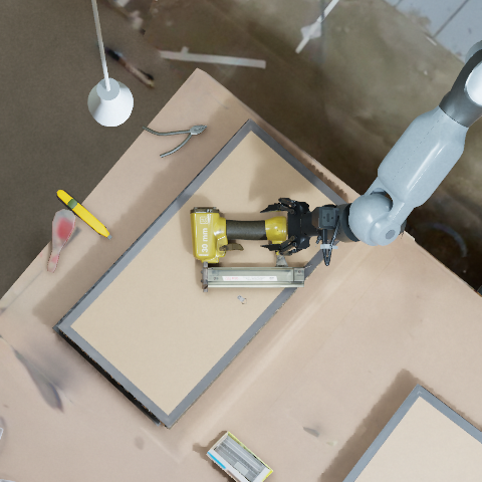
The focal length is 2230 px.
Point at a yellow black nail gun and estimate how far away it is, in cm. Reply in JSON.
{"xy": [214, 229], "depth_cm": 445.4}
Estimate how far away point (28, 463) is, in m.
4.537
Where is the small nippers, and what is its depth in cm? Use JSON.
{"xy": [195, 129], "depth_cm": 462.2}
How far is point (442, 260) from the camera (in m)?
5.497
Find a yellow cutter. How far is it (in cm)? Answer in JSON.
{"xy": [83, 215], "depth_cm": 460.1}
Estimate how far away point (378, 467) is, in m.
4.401
